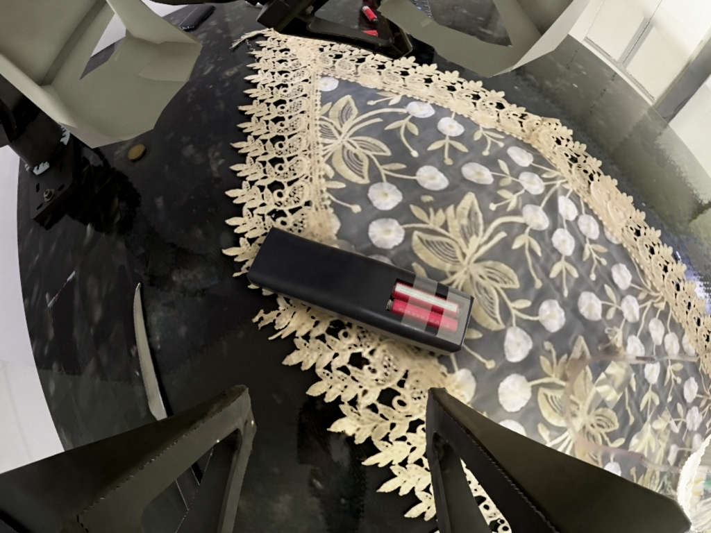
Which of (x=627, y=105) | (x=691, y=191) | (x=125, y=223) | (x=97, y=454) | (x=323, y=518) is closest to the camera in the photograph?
(x=97, y=454)

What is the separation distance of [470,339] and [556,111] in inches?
12.13

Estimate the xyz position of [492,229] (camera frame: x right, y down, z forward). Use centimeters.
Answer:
(11.1, -3.0, 25.2)

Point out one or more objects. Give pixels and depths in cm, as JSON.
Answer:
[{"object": "knife", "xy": [145, 360], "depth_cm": 20.3}, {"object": "black remote", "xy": [275, 262], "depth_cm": 21.8}, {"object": "black flat slab", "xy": [204, 13], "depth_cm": 38.2}, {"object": "floral table runner", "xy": [589, 377], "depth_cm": 20.8}]

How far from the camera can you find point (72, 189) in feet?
0.827

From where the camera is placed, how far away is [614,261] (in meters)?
0.246

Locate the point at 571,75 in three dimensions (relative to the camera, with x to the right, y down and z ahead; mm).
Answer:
(320, -283, 363)

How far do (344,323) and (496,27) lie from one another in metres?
0.504

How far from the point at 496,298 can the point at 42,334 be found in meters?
0.393

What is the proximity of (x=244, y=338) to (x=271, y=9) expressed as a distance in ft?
0.662

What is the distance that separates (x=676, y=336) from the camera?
220 millimetres

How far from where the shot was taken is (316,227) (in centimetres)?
24.6

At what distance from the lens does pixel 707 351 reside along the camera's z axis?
0.213 m

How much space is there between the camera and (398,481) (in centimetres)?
18.2

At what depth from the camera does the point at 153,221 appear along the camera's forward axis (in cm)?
24.8

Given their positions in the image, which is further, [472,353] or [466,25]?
[466,25]

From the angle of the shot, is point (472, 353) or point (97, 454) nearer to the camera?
point (97, 454)

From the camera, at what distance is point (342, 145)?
27.7cm
